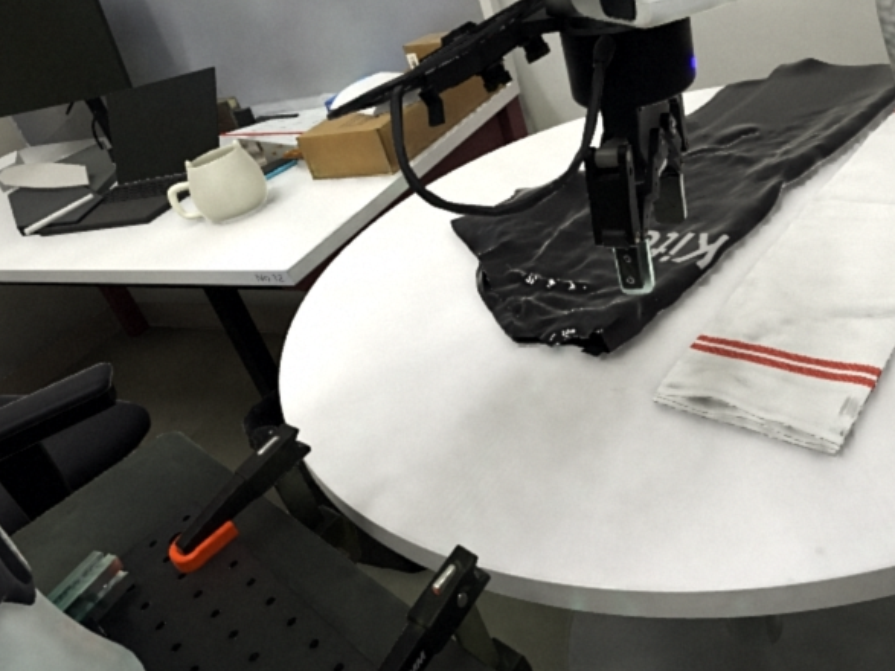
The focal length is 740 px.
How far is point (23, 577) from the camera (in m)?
0.325
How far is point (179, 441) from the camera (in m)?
0.642
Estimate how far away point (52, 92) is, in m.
1.848
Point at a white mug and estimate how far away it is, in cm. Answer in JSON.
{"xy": [226, 191], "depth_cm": 120.3}
